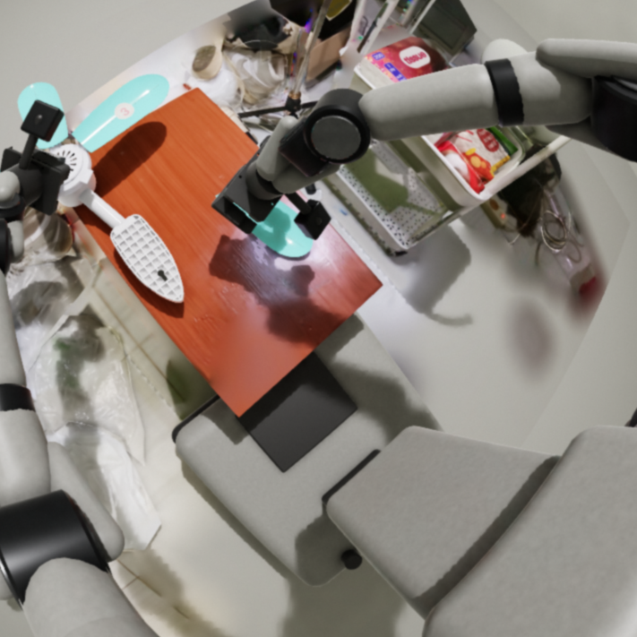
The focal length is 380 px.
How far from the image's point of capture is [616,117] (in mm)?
199

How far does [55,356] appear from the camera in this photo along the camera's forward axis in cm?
70.7

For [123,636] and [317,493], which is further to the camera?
[317,493]

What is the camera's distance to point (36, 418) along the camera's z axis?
0.228 meters

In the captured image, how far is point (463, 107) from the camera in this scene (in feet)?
0.876

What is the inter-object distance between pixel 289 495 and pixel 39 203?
26.03 inches

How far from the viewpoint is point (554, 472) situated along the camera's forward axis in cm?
20.0

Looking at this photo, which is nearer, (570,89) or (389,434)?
(570,89)

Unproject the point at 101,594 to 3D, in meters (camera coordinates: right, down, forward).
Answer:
(-0.116, 0.150, 0.141)

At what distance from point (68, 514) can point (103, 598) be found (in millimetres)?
59

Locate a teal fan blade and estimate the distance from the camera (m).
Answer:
[97, 124], 0.466 m

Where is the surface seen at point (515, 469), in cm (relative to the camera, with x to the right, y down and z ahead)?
(16.3, 12.4, 26.5)

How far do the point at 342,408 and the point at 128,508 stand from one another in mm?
552

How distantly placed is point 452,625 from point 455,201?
0.728 m

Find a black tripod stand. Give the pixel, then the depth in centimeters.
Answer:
(296, 94), 89.4 centimeters

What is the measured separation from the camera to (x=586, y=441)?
0.196 meters

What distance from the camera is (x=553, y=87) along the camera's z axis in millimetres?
225

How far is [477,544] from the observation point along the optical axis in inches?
8.77

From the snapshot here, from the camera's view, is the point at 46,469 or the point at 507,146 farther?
the point at 507,146
